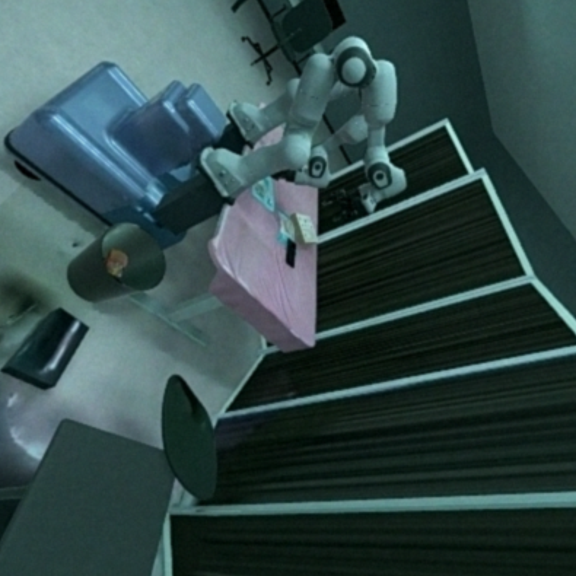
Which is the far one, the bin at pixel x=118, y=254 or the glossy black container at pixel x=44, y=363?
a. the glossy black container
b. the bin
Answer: b. the bin
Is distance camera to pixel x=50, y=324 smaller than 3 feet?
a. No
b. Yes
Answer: a. No
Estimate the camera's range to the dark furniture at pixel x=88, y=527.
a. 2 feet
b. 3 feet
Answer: b. 3 feet
